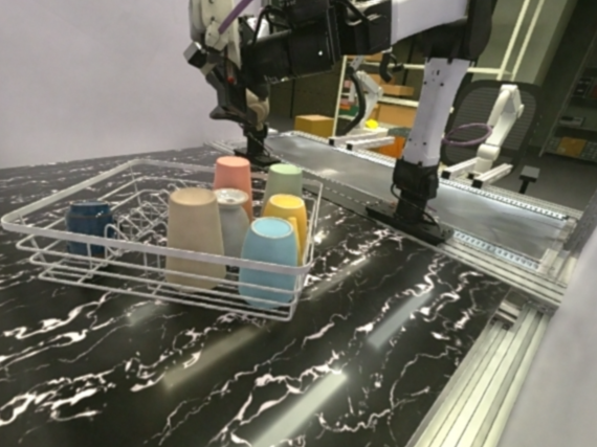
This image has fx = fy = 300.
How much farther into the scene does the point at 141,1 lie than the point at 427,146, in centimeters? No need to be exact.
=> 32 cm.
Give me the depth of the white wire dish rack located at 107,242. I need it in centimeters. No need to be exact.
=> 35 cm.
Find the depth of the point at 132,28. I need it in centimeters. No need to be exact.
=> 93 cm.
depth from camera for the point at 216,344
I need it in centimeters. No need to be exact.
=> 37 cm.
